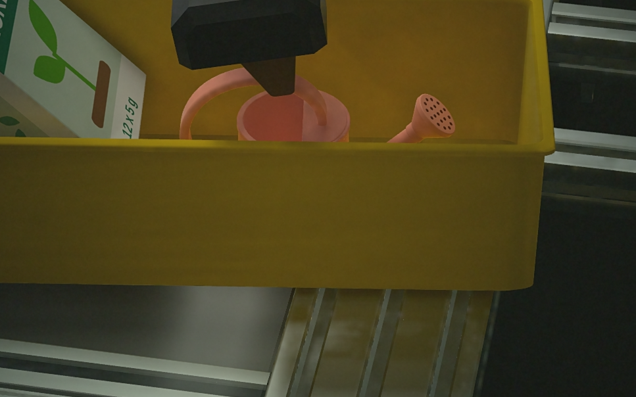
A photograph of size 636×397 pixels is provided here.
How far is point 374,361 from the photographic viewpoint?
1221 mm

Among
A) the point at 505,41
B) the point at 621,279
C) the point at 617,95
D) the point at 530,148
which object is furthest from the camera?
the point at 617,95

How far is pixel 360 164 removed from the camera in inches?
46.88

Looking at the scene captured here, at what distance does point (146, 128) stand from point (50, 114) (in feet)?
0.388

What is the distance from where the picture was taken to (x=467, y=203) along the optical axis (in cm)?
120.3

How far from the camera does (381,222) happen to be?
1211 mm

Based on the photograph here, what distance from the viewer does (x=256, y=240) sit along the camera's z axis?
121.8 cm

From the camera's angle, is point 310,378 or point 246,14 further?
point 310,378

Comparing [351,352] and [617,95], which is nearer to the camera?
[351,352]

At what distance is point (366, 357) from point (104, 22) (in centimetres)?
21.0

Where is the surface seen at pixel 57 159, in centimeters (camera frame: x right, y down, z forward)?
(-11.4, -1.7, 119.2)

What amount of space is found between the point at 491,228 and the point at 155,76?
0.193m

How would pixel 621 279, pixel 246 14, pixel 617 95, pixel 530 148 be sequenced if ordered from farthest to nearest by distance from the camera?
pixel 617 95 > pixel 621 279 > pixel 530 148 > pixel 246 14

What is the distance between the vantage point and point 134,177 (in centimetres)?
119.7

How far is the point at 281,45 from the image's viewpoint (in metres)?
1.110

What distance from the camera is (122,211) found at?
121.0cm

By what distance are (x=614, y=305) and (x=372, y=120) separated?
1125 millimetres

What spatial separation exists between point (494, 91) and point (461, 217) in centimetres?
11.5

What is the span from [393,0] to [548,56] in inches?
6.85

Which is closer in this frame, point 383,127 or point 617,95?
point 383,127

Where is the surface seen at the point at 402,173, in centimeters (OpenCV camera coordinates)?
(3.7, -1.1, 119.3)

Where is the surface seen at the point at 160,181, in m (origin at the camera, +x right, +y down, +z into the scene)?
(-0.069, -0.007, 1.198)

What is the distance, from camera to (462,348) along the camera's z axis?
121.5 cm
